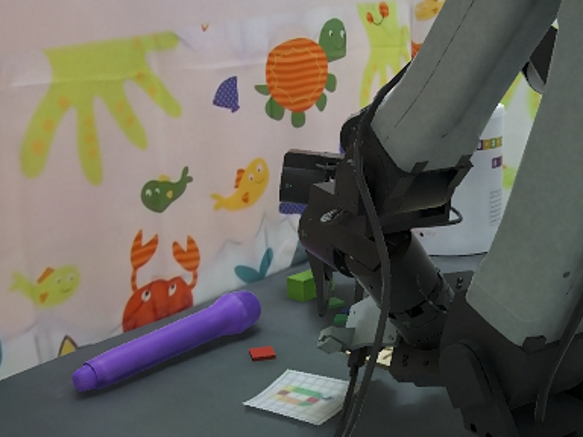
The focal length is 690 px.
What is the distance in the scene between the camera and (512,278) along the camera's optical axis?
0.400m

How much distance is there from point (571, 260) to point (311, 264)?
1.630 ft

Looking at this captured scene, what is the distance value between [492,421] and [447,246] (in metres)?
0.685

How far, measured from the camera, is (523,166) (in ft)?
1.269

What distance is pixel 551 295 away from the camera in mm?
385

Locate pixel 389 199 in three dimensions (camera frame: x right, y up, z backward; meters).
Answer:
(0.069, 0.013, -0.491)

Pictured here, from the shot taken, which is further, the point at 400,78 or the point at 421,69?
the point at 400,78

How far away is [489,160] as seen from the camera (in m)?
1.070

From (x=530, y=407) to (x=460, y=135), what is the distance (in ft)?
0.590

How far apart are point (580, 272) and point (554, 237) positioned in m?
0.027

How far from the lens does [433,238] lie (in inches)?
42.87

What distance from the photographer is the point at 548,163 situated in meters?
0.370

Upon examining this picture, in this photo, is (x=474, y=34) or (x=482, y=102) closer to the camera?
(x=474, y=34)

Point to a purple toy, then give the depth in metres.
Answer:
(182, 337), 0.740 metres

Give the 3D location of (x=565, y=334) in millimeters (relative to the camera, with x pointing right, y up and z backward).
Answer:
(156, -66, -402)

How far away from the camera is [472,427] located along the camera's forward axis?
1.426 ft

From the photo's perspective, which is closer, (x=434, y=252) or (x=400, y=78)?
(x=400, y=78)

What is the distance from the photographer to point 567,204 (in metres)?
0.365

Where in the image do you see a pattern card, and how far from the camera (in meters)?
(292, 398), 0.642 meters
